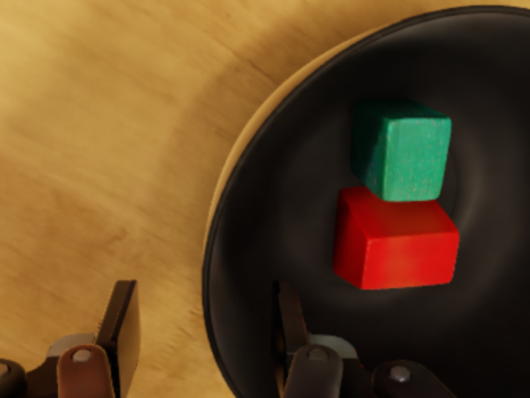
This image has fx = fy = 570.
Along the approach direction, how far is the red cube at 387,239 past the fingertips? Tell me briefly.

37 millimetres more.

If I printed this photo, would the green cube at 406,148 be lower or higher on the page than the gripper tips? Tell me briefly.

In the photo, the green cube at 406,148 appears higher than the gripper tips.

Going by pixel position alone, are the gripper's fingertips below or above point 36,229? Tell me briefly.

The gripper's fingertips appear below point 36,229 in the photo.

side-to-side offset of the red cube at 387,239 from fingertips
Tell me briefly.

About 69 millimetres right, I think.

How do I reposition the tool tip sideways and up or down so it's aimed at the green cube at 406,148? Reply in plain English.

73 millimetres right and 42 millimetres up to line up with the green cube at 406,148.

